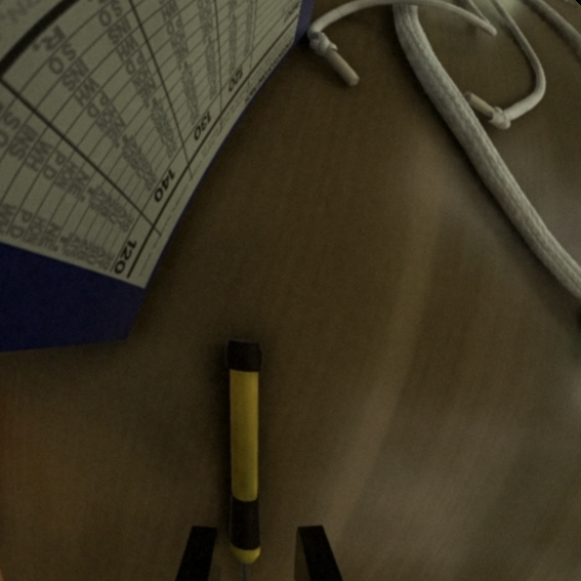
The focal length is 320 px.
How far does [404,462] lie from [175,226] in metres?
0.117

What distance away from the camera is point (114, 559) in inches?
3.42

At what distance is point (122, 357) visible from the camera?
0.098 meters

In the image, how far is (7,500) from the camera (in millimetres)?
83

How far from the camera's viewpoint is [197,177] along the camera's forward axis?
92 millimetres

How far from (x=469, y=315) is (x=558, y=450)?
10.3 centimetres

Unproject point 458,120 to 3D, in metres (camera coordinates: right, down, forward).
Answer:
(0.072, -0.072, 0.109)

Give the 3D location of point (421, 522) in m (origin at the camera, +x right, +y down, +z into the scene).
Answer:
(0.060, 0.094, 0.102)

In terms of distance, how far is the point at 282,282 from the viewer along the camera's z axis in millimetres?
106

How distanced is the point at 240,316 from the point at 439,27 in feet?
0.652

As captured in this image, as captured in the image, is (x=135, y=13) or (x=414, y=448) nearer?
(x=135, y=13)

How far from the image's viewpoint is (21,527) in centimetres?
8.2

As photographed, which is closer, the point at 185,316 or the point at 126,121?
the point at 126,121

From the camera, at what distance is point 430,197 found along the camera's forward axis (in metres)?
0.115

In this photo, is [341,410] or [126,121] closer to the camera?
[126,121]

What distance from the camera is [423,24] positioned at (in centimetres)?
12.9

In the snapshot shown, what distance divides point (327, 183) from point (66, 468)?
0.151 meters
